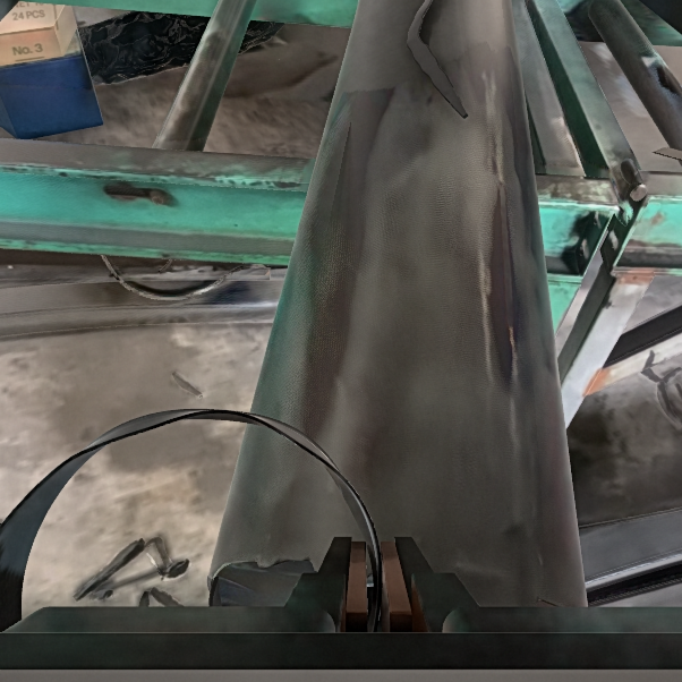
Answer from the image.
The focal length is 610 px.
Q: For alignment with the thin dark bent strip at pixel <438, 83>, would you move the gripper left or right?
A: right
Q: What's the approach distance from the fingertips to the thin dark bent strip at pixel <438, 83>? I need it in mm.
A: 205
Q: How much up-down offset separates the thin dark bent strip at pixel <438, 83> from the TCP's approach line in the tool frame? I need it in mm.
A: 221 up
